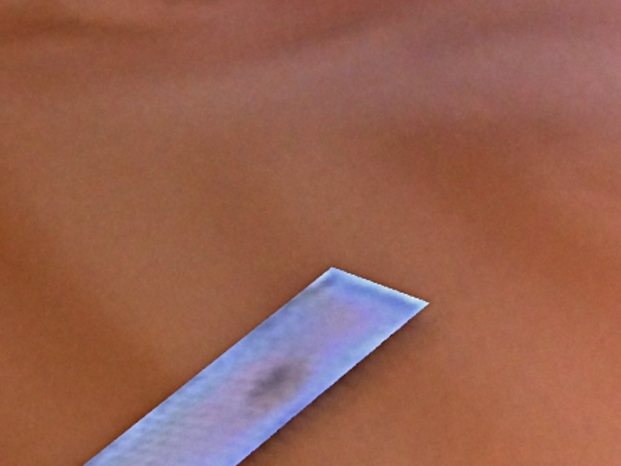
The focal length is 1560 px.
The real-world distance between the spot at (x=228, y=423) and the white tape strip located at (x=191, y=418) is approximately 0.4 cm.
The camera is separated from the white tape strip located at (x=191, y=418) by 16.5 cm.
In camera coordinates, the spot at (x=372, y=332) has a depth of 17.1 cm.
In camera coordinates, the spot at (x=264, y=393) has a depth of 16.7 cm.
